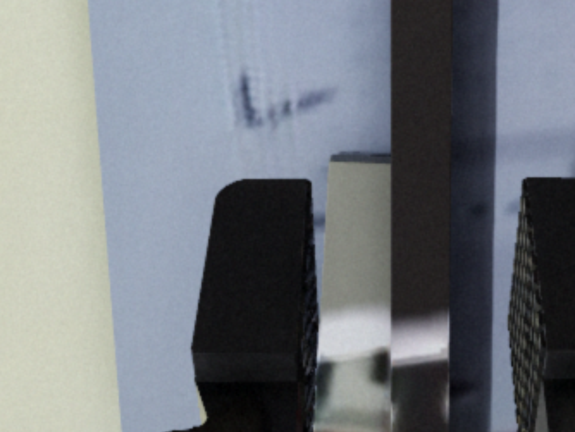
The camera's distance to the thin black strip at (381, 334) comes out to 166 millimetres.
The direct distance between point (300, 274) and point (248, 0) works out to 75 millimetres.
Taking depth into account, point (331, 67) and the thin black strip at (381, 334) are 37 millimetres apart.
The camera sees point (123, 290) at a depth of 172 millimetres.
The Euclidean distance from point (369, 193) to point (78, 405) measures 56 millimetres.
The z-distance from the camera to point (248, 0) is 160 millimetres.
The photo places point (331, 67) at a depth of 161 millimetres.
